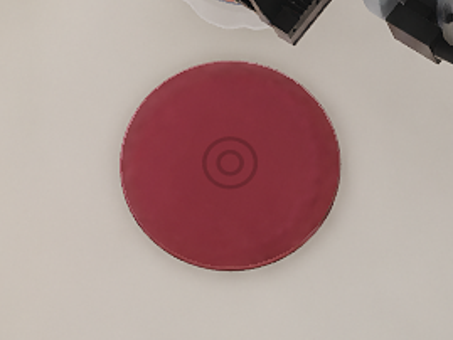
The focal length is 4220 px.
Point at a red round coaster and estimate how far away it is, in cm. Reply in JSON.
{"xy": [199, 154], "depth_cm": 171.8}
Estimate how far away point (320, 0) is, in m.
1.590
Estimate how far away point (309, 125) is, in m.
1.723
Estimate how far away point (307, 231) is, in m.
1.707
